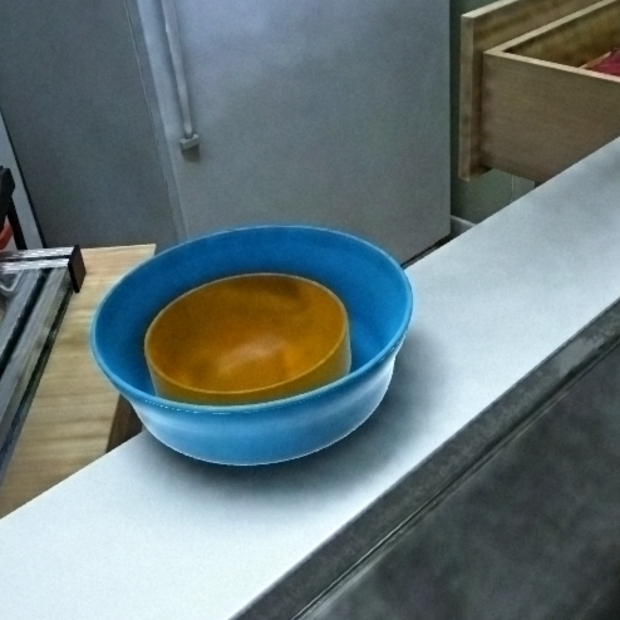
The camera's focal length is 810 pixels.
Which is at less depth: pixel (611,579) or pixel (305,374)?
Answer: Pixel (305,374) is nearer the lens.
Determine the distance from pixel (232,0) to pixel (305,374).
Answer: It's about 123.4 centimetres.
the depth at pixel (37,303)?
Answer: It's 71.3 centimetres away.
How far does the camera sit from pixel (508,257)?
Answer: I'd say 38.5 centimetres.
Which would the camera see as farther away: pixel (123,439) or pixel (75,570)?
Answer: Pixel (123,439) is further.
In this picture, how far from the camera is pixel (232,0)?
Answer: That's 137.6 centimetres.
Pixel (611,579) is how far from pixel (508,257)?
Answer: The distance is about 21.4 centimetres.
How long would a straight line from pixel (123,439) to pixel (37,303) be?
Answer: About 15.4 centimetres apart.
